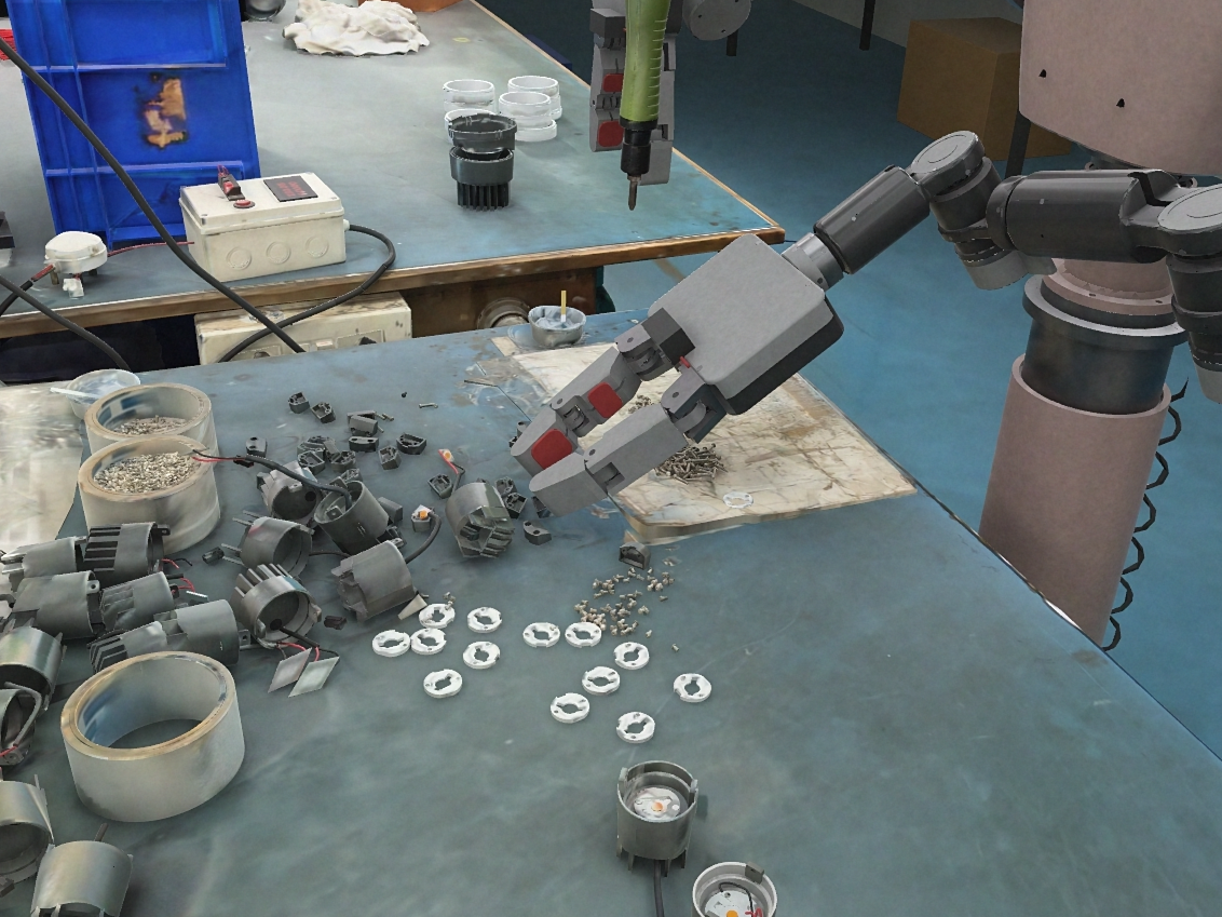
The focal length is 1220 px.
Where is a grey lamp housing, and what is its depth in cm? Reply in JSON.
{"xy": [725, 874], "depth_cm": 64.2}
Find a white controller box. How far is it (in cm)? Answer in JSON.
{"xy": [234, 227], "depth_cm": 135.2}
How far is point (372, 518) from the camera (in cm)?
91.1
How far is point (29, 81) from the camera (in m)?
1.343
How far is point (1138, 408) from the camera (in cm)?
118.4
